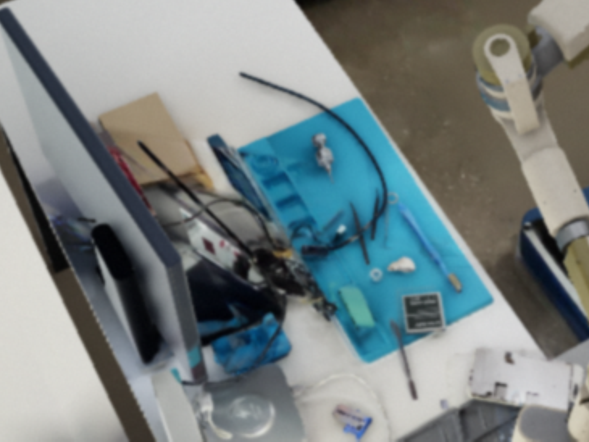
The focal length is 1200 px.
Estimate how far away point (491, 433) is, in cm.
162.8
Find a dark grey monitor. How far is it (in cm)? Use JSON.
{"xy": [158, 291], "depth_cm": 148.1}
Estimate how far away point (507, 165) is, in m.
2.87
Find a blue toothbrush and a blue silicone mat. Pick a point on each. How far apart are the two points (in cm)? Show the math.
Blue toothbrush: at (405, 215), depth ≈ 182.4 cm
Blue silicone mat: at (354, 268), depth ≈ 177.6 cm
Difference in the image plane ≈ 10.8 cm
Depth difference = 182.4 − 177.6 = 4.8 cm
Total distance = √(difference in the image plane² + depth difference²) = √(10.8² + 4.8²) = 11.8 cm
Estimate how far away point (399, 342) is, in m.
1.70
